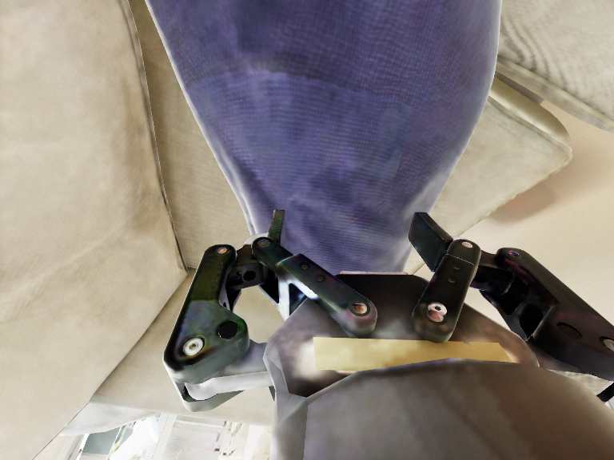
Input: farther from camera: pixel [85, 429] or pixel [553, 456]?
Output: pixel [85, 429]
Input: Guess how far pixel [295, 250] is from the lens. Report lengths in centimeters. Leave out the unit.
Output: 21.9
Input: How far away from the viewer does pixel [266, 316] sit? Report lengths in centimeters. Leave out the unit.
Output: 55.8
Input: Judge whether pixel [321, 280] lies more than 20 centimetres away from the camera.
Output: no
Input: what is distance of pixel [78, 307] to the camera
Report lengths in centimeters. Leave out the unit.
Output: 27.5
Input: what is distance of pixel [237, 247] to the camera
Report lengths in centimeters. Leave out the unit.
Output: 50.3
